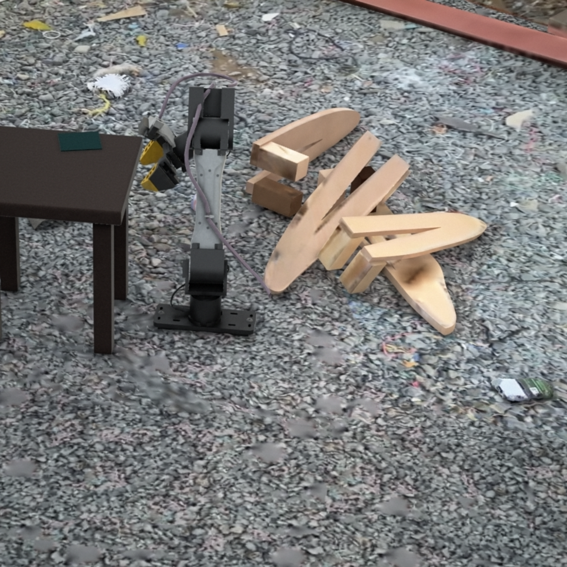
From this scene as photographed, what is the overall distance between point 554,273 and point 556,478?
70.1 centimetres

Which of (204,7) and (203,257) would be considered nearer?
(203,257)

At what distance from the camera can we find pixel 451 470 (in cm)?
365.9

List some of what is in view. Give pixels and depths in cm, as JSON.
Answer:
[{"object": "dark brown table", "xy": [99, 203], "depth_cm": 371.2}, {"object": "dark green square", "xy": [68, 145], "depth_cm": 388.5}]

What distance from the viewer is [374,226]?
412.2 cm

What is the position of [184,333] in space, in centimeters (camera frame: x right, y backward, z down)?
(-19.5, -395.0, 9.8)

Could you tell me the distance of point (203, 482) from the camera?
3.57 metres

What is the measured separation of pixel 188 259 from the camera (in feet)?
12.88

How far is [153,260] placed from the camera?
4.17 meters

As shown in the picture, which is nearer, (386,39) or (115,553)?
(115,553)

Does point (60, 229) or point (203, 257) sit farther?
point (60, 229)

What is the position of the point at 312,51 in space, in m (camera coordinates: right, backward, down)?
(0.074, -5.037, -0.582)

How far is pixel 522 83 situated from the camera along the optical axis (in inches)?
196.35

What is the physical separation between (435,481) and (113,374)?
2.161 ft

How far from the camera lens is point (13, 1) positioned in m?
5.19

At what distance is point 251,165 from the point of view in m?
4.52

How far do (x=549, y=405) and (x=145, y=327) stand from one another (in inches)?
31.69

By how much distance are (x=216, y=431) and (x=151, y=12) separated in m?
1.78
